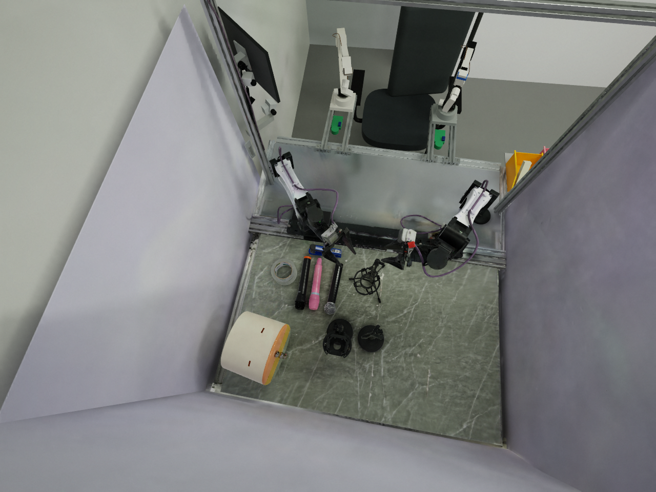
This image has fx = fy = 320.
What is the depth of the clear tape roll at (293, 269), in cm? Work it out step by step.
Actual size ≈ 12.0 cm
Edges: (278, 259), (290, 283)
Apparent size = sqrt((290 - 278)^2 + (283 - 259)^2) = 27 px
Depth = focal length * actual size / apparent size = 320 * 12.0 / 27 = 142.2 cm
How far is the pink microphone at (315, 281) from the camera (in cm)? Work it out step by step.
Actual size ≈ 23.8 cm
Edges: (313, 309), (317, 258)
Apparent size = sqrt((317 - 313)^2 + (309 - 258)^2) = 51 px
Depth = focal length * actual size / apparent size = 320 * 23.8 / 51 = 149.3 cm
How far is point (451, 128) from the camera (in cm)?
171.3
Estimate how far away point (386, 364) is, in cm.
132.6
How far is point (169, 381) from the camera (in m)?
1.043
